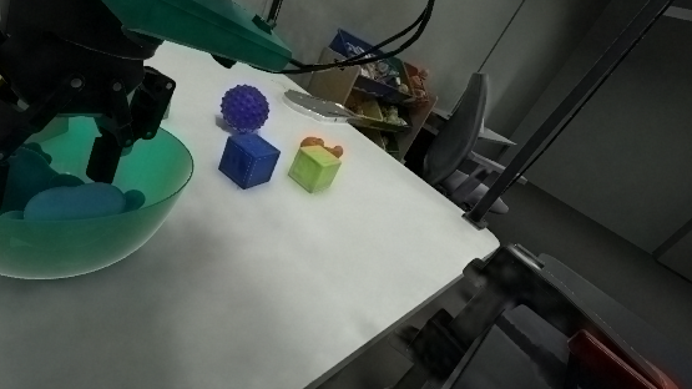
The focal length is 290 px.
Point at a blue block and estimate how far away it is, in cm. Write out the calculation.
Position in the image: (257, 167)
Edge pixels: (223, 151), (273, 170)
Size in the image = √((273 − 223)² + (170 − 151)²) = 53 px
Physical size ≈ 7.3 cm
Depth = focal length × physical size / size in the image = 290 × 7.3 / 53 = 39.9 cm
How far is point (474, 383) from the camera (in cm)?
14.4
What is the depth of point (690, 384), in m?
0.23
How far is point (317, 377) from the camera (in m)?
0.22
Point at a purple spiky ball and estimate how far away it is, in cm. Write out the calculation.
Position in the image: (254, 109)
Edge pixels: (234, 87), (255, 129)
Size in the image = √((255 − 234)² + (129 − 87)²) = 47 px
Physical size ≈ 8.0 cm
Depth = focal length × physical size / size in the image = 290 × 8.0 / 47 = 49.4 cm
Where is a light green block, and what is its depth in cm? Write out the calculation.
Position in the image: (307, 163)
Edge pixels: (294, 159), (334, 179)
Size in the image = √((334 − 294)² + (179 − 159)²) = 45 px
Physical size ≈ 7.4 cm
Depth = focal length × physical size / size in the image = 290 × 7.4 / 45 = 47.7 cm
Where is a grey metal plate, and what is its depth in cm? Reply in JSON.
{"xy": [307, 104], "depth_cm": 84.2}
